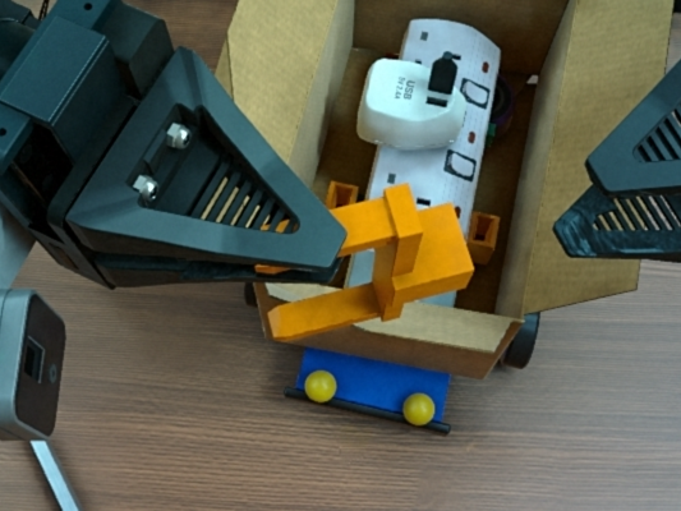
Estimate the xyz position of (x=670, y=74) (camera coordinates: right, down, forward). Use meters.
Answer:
(0.114, -0.063, 0.302)

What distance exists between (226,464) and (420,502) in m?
0.128

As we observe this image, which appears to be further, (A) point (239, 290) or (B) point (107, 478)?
(A) point (239, 290)

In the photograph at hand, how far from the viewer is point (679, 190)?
294 mm

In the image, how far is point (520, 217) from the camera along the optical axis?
55.7 centimetres

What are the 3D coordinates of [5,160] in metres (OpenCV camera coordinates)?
(-0.091, -0.026, 0.243)

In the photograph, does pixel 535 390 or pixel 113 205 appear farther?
pixel 535 390

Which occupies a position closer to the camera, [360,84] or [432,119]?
[432,119]

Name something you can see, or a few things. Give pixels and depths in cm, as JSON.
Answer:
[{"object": "orange bracket", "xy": [409, 270], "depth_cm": 31.7}, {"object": "white charger plug adapter", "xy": [414, 118], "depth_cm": 52.5}]

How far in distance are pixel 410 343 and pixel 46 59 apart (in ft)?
1.040

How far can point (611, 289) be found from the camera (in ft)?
1.426

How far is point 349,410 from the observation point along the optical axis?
565mm

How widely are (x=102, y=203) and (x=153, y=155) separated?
22 mm

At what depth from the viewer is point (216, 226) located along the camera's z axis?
275 millimetres

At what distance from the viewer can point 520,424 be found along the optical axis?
23.17 inches

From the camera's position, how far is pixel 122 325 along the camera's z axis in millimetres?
610

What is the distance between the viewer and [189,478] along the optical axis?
1.879 feet

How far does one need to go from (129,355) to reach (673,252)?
1.255 ft
